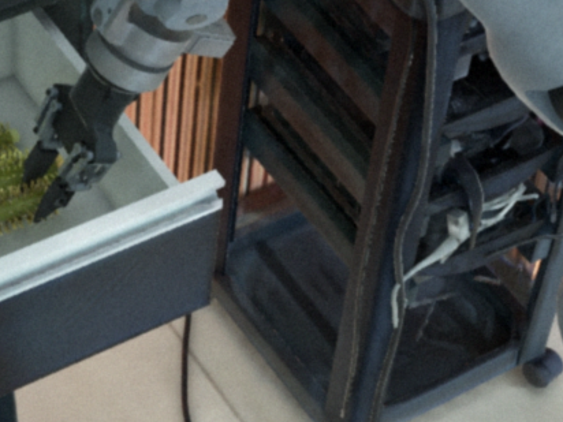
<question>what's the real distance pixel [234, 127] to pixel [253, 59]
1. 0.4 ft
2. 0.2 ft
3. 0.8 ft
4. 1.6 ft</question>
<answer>1</answer>
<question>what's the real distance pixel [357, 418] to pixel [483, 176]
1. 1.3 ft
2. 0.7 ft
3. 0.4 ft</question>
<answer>1</answer>
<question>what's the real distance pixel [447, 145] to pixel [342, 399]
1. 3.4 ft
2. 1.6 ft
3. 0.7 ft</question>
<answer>2</answer>
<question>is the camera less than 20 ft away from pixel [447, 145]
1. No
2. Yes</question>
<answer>2</answer>
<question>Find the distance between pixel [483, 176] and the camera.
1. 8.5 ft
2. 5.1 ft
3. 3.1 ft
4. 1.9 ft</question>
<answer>1</answer>
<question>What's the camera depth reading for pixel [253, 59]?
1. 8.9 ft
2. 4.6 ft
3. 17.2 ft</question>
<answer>1</answer>
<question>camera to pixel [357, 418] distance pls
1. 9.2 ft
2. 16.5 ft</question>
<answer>1</answer>
